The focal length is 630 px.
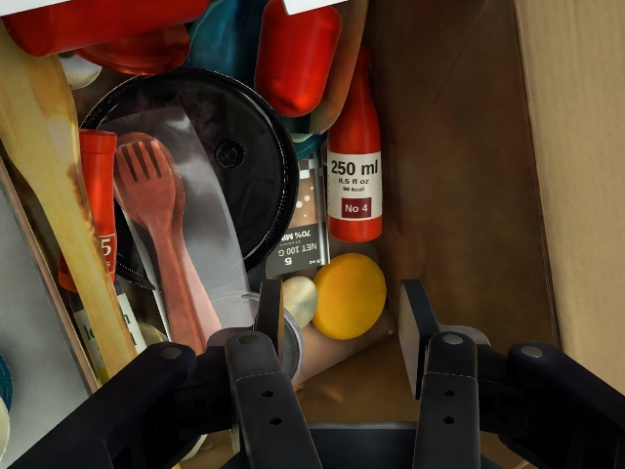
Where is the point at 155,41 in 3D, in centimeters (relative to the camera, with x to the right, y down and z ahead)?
(-7.8, -9.6, 31.6)

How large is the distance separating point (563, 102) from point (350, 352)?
0.769ft

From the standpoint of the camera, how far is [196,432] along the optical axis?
15.5 cm

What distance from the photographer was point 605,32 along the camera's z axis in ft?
0.84

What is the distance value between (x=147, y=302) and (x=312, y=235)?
0.10m

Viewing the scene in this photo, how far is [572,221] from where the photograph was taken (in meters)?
0.28

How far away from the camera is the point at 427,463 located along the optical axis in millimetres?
111

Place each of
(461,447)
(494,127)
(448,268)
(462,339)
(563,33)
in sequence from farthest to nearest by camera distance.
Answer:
1. (448,268)
2. (494,127)
3. (563,33)
4. (462,339)
5. (461,447)

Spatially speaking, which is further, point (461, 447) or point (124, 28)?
point (124, 28)

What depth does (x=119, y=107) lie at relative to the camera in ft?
1.02

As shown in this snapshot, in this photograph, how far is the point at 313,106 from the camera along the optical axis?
33.8cm

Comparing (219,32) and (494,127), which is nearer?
(494,127)

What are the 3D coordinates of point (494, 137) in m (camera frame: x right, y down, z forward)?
(0.083, -0.045, 0.289)

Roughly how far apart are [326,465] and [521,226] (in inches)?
8.08

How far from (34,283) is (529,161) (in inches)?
10.51

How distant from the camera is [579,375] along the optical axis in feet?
0.47

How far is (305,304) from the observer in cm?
39.9
